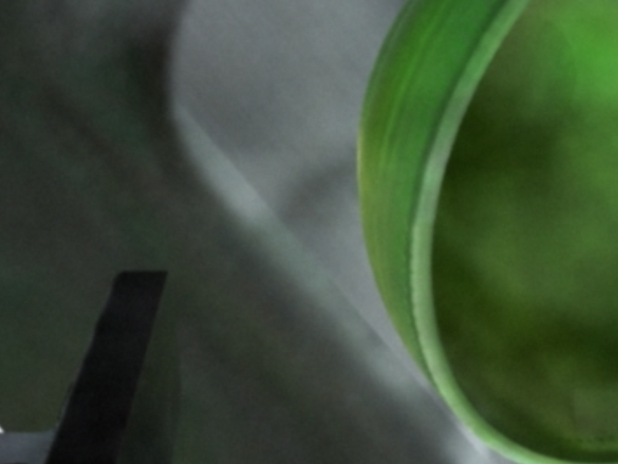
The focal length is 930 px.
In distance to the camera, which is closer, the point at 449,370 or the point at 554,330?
the point at 449,370

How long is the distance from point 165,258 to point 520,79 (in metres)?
0.119

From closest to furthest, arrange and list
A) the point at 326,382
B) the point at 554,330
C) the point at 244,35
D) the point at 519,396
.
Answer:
the point at 519,396 → the point at 554,330 → the point at 244,35 → the point at 326,382

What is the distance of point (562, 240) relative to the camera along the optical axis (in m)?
0.277

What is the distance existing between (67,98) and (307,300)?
9.9cm

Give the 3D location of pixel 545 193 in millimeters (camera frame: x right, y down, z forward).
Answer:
(70, -11, 279)

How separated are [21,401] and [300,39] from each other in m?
0.141

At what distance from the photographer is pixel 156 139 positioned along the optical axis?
0.965ft

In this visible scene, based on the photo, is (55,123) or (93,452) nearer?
(93,452)

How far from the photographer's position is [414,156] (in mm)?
172

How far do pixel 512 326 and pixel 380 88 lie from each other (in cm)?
9.7

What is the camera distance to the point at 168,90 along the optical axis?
0.292 meters

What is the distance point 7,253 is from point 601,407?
156mm

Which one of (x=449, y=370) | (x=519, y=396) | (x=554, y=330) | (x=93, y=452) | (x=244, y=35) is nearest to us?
(x=93, y=452)

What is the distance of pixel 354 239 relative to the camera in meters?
0.300

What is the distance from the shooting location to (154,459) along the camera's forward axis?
0.098m

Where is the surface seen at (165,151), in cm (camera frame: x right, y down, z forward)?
(-4.5, -2.5, 29.5)

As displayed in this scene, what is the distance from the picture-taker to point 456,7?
0.173 meters

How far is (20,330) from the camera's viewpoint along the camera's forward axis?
21.3 centimetres

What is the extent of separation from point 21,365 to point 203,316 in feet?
0.295

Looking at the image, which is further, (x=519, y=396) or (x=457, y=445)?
(x=457, y=445)

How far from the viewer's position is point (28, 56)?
28.0 centimetres

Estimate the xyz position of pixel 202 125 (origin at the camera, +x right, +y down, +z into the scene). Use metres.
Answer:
(-0.034, -0.034, 0.294)
